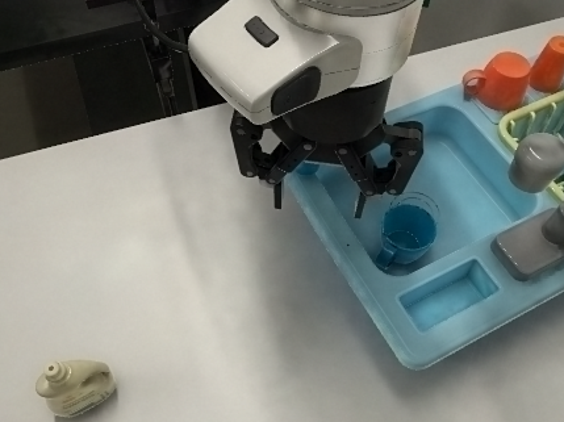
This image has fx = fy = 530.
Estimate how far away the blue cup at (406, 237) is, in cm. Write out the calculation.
Physical size ~ 6.4 cm
Opposite edges: (403, 264), (411, 205)
Apparent size = sqrt((411 - 403)**2 + (264 - 205)**2) = 60 px
Distance from the camera = focal length * physical size / apparent size = 530 * 6.4 / 60 = 56.5 cm
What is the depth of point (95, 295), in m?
0.594
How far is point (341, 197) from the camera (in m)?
0.623
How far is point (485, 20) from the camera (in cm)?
119.9
